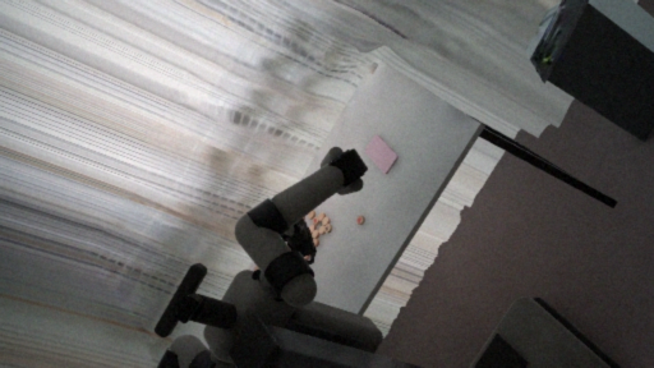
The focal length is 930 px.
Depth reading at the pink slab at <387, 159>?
about 2.59 m
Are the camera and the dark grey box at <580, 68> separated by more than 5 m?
nope
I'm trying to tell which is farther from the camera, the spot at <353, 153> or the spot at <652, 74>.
the spot at <652, 74>
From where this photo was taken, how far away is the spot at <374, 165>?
about 2.63 m
